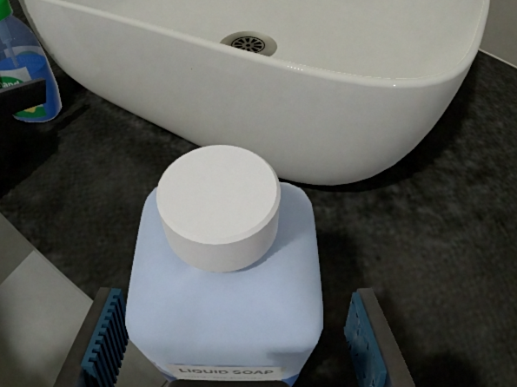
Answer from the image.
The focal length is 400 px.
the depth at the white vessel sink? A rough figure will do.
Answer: ~20 cm.
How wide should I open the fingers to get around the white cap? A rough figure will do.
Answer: ~3 cm.
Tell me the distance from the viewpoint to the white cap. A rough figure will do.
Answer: ~10 cm.
